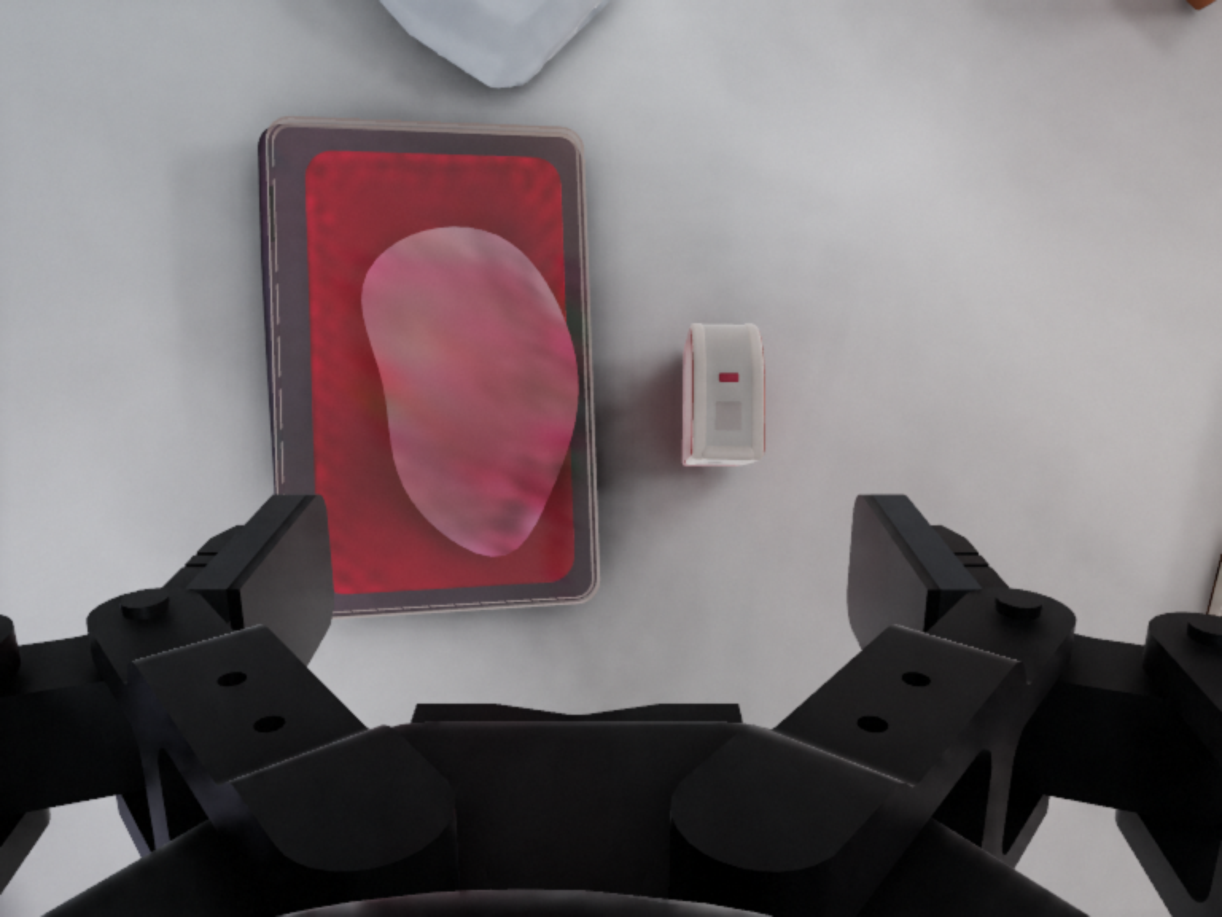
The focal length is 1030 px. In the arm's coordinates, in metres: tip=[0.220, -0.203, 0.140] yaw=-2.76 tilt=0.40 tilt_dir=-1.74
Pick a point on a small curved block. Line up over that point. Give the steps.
Small curved block: pixel (710, 358)
Going straight down, the gripper lands at: (513, 522)
Offset right in the picture ≈ 0.039 m
Offset up in the picture ≈ 0.037 m
Picture right, in the arm's axes = (cos(yaw), sin(yaw)) = (cos(-2.76), sin(-2.76)) = (-0.928, -0.372)
Picture up, in the arm's axes = (-sin(yaw), cos(yaw)) = (0.372, -0.928)
Move = offset right × picture right + offset up × picture up = 0.039 × (-0.928, -0.372) + 0.037 × (0.372, -0.928) = (-0.022, -0.049) m
Target = tip + move = (0.220, -0.203) + (-0.022, -0.049) = (0.198, -0.252) m
Distance to move = √((-0.022)² + (-0.049)²) = 0.054 m
Lined up before moving (within 0.02 m)? 0.054 ≥ 0.02, so no
